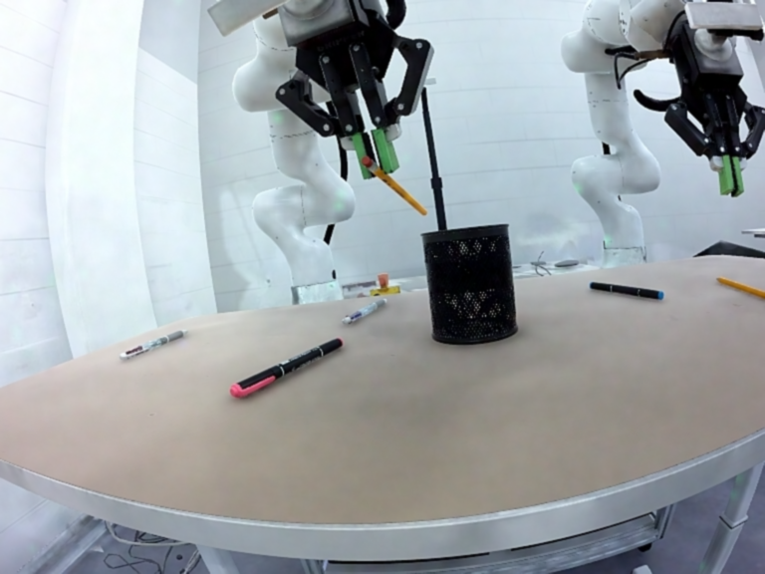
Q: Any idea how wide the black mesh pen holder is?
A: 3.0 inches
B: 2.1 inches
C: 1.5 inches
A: A
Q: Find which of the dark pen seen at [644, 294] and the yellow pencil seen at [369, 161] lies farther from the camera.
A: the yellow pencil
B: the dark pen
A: B
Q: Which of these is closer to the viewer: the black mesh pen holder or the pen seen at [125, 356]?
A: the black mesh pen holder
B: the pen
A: A
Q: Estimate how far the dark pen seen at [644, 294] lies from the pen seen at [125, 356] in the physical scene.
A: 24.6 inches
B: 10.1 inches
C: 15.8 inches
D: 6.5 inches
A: A
